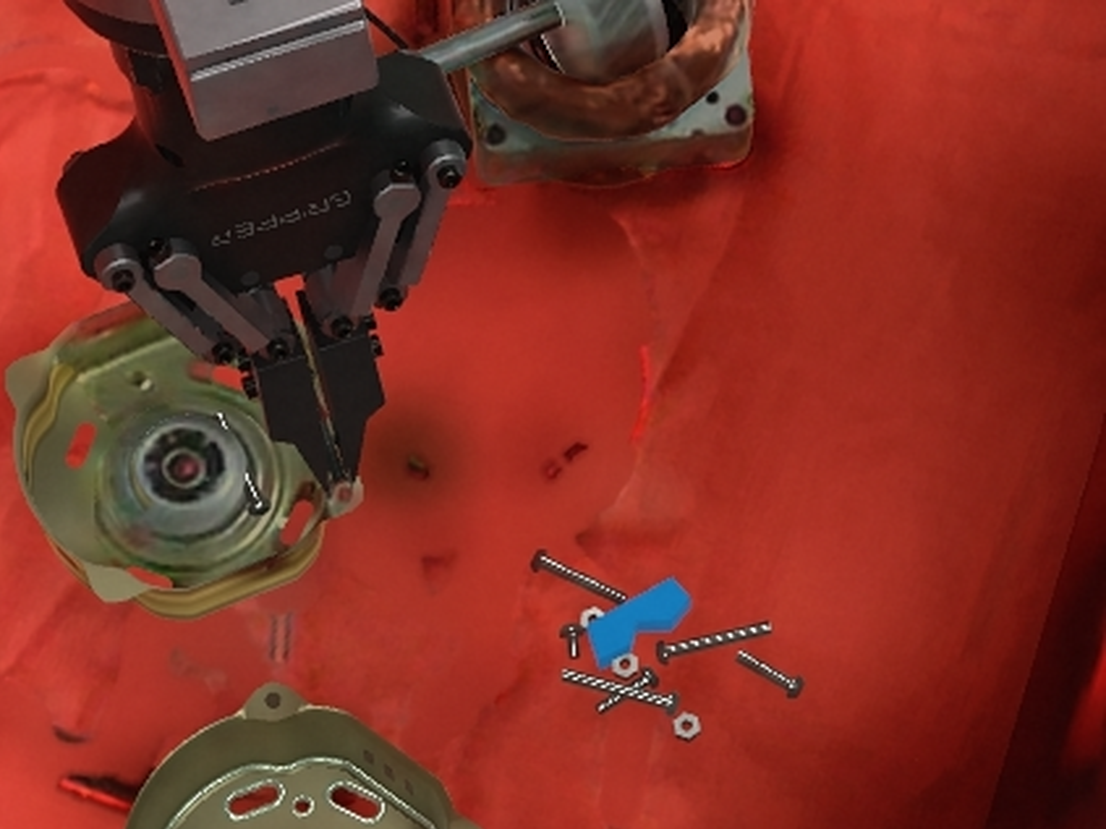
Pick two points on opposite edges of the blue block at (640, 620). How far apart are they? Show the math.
True span: about 2.7 cm
Opposite edges: (591, 648), (687, 594)
Span in the image = sqrt((687 - 591)^2 + (648 - 594)^2) = 110 px
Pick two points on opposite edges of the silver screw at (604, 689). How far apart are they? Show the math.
True span: about 2.9 cm
Opposite edges: (562, 681), (679, 704)
Span in the image = sqrt((679 - 562)^2 + (704 - 681)^2) = 119 px
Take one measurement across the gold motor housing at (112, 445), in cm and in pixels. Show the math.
True span: about 8.7 cm
Opposite edges: (10, 363), (285, 583)
Span in the image = sqrt((285 - 10)^2 + (583 - 363)^2) = 352 px
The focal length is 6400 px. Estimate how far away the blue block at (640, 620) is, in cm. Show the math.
Depth = focal length * true span / span in the image = 6400 * 2.7 / 110 = 157.1 cm
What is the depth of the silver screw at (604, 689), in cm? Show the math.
Depth = focal length * true span / span in the image = 6400 * 2.9 / 119 = 156.0 cm
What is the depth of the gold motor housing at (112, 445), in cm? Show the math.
Depth = focal length * true span / span in the image = 6400 * 8.7 / 352 = 158.2 cm
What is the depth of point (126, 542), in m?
1.59
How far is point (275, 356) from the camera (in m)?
1.48
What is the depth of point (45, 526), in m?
1.56
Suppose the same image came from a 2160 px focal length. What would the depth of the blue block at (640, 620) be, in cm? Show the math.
Depth = focal length * true span / span in the image = 2160 * 2.7 / 110 = 53.0 cm
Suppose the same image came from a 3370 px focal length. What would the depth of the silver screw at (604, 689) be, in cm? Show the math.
Depth = focal length * true span / span in the image = 3370 * 2.9 / 119 = 82.1 cm
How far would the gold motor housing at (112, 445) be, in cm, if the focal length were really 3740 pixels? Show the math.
Depth = focal length * true span / span in the image = 3740 * 8.7 / 352 = 92.4 cm
